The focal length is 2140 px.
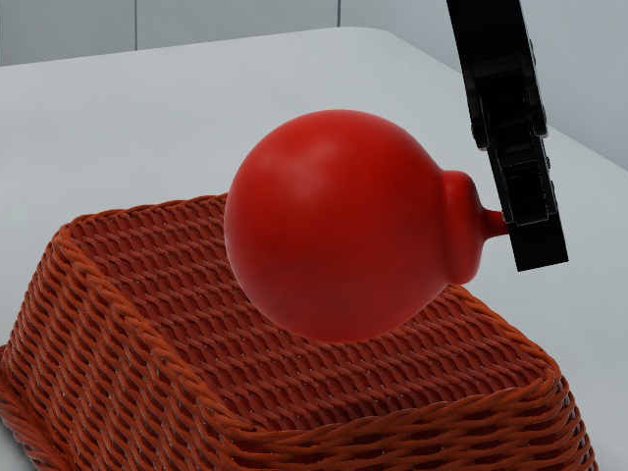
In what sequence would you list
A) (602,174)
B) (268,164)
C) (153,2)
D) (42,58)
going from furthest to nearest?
(42,58)
(153,2)
(602,174)
(268,164)

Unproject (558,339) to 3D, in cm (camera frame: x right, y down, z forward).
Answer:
(12.5, 5.3, 109.4)

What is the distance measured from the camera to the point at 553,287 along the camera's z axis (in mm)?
1152

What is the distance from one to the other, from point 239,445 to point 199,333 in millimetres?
90

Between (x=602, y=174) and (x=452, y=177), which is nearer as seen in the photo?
(x=452, y=177)

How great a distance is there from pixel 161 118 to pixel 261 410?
1.933 feet

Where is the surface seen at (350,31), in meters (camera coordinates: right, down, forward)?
(0.027, -0.149, 1.565)

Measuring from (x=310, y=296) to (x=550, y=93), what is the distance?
0.674 meters

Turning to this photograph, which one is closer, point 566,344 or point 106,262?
point 106,262

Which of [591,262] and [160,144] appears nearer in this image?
[591,262]

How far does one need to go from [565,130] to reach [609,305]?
0.859 ft

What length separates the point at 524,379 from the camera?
2.786 ft

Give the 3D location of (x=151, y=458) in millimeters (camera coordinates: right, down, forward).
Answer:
(-65, 89, 854)

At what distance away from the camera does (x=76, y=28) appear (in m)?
2.166

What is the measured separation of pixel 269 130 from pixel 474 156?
134 millimetres

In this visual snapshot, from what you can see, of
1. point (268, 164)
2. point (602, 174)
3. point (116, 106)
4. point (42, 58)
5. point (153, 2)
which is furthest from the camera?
point (42, 58)

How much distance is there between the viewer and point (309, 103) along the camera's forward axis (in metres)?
1.417

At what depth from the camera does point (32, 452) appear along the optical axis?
94.3 cm

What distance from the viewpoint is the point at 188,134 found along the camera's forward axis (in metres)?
1.356

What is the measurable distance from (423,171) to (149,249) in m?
0.242

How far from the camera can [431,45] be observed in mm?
1514

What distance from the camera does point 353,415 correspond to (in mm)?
813

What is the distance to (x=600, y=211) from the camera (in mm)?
1255
